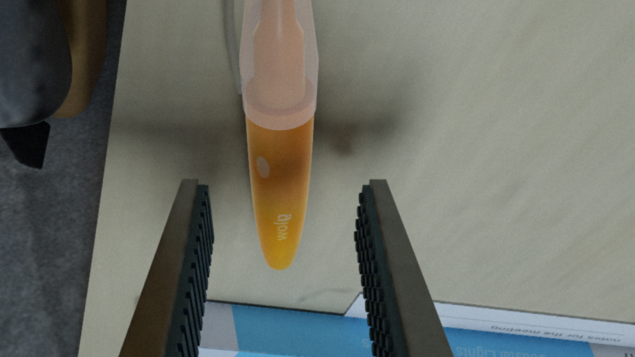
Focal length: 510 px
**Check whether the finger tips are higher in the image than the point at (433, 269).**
Yes.

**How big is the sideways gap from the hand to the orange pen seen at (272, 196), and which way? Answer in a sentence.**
Measured left/right from the fingertips, the orange pen seen at (272, 196) sits 0.4 cm left.

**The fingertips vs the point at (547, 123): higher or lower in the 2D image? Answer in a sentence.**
In the 2D image, the fingertips appear lower than the point at (547, 123).

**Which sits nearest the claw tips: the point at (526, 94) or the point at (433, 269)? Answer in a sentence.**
The fingertips lie closer to one of the point at (526, 94) and the point at (433, 269): the point at (526, 94).

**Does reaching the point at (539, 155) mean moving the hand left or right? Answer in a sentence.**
To bring the tool in line with the point at (539, 155), nudge it right.

